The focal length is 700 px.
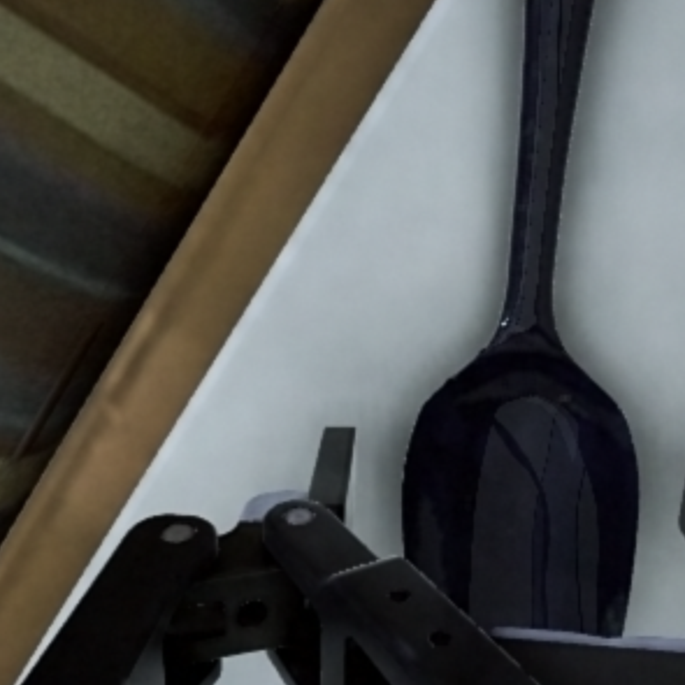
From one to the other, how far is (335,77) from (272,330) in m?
0.073

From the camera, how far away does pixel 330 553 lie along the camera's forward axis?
0.339ft

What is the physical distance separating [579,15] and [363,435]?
0.104 metres

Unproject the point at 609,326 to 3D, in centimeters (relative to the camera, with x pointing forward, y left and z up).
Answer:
(16.5, -6.4, 0.4)

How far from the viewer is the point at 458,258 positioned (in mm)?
163

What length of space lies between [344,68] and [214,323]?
8.1 cm

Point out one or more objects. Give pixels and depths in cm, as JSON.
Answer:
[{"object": "black spoon", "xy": [484, 505], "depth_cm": 16.9}]

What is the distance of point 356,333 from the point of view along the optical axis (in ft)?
0.554

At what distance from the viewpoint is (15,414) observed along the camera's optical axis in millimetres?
244

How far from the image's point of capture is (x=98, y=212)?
0.220 m

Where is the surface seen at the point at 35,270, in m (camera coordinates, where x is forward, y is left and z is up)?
(0.224, 0.095, 0.022)

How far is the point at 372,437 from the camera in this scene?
0.577 feet

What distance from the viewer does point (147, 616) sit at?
90mm

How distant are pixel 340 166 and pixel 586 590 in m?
0.113

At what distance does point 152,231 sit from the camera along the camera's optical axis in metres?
0.232
